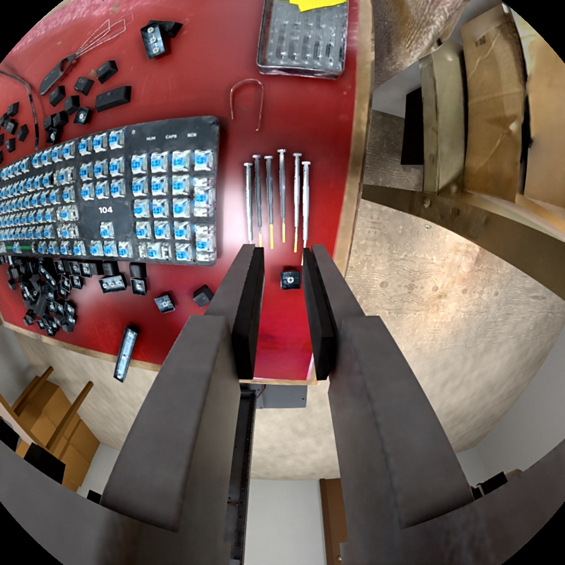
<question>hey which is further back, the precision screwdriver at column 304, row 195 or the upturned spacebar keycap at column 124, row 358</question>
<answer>upturned spacebar keycap</answer>
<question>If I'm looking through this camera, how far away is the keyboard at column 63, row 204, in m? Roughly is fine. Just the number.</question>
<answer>0.17</answer>
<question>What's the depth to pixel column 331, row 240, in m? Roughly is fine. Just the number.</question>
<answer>0.22</answer>
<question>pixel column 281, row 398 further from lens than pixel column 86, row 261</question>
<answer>yes</answer>
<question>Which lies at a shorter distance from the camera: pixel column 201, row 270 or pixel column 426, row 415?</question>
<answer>pixel column 426, row 415</answer>
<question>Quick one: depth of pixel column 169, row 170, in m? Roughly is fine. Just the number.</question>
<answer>0.17</answer>
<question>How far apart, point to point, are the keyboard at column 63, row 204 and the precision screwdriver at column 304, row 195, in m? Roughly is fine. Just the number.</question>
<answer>0.25</answer>
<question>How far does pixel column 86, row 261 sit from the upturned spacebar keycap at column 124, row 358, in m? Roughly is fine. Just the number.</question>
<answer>0.13</answer>
